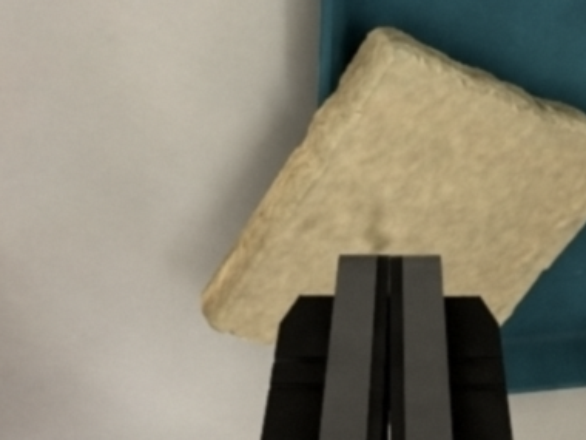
**Question:** Compute the depth of the point at [414, 193] in camera coordinates. Answer in a sentence.
**Answer:** The point at [414, 193] sits 26.1 centimetres from the camera.

**Question:** How far is the point at [313, 156] from me, looking through this camera? Answer in a sentence.
**Answer:** From the viewpoint of this photo, the point at [313, 156] is 24.9 centimetres away.

**Question:** Of the point at [451, 198] and the point at [373, 263], which sits deeper in the scene? Answer in a sentence.
**Answer:** Depth comparison of the point at [451, 198] and the point at [373, 263]: the farther is the point at [451, 198].

**Question:** Need the closer of the point at [398, 44] and the point at [423, 380] to the camera. Answer in a sentence.
**Answer:** Comparing how far the point at [398, 44] and the point at [423, 380] are from the camera, the nearer is the point at [423, 380].

**Question:** Has the point at [469, 87] got more than 43 centimetres of space between it and the camera? Write 1 for yes and 0 for no.
**Answer:** 0

**Question:** What distance separates the point at [414, 193] from the point at [373, 263]? Answer in a sentence.
**Answer:** distance from the point at [414, 193] to the point at [373, 263] is roughly 13.7 centimetres

